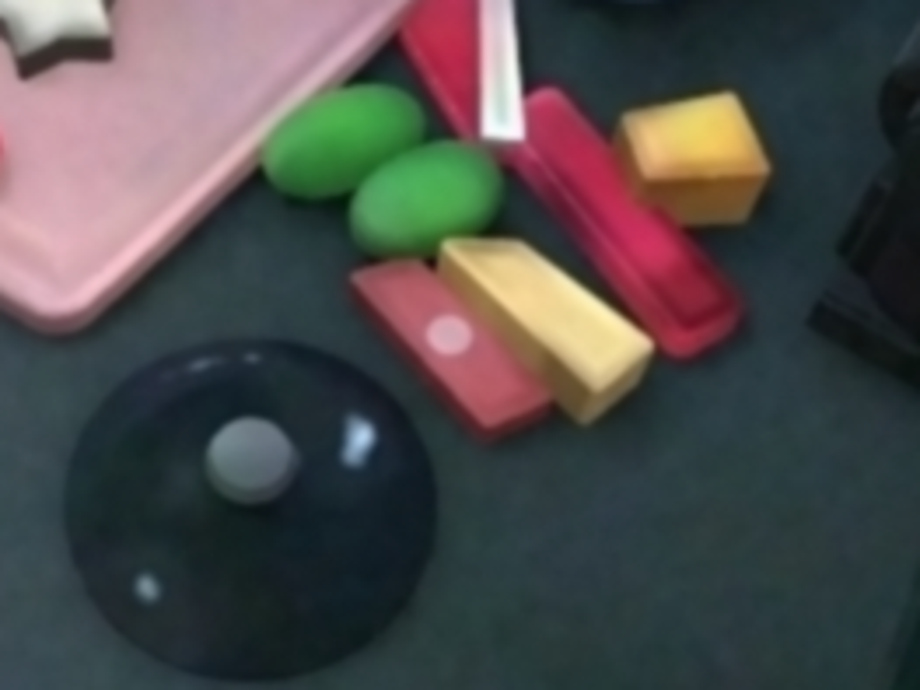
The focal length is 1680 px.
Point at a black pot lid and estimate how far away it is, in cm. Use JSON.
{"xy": [309, 485], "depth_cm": 52.6}
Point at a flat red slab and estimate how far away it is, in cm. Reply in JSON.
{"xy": [589, 176], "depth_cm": 58.8}
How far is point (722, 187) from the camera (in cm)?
57.6
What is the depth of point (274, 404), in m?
0.541
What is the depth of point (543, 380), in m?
0.560
